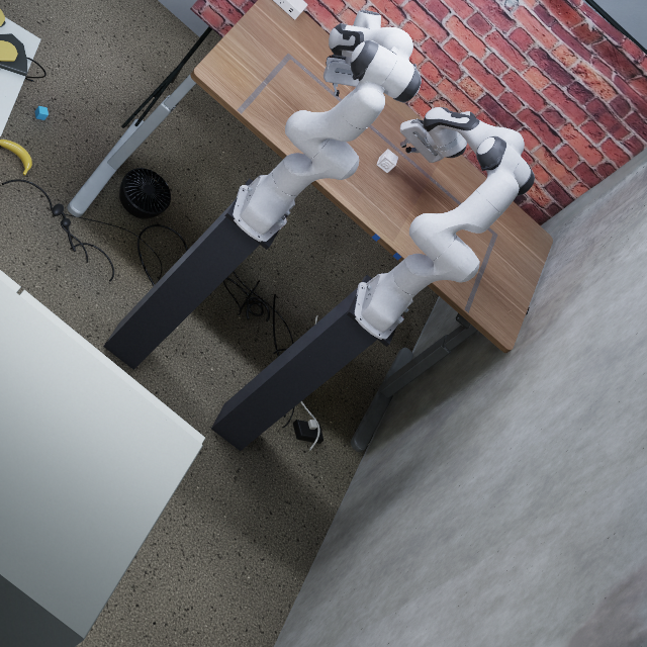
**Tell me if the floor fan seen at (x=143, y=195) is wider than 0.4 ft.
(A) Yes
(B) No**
A

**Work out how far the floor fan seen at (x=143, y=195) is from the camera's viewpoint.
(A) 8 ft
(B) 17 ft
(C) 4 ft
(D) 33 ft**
B

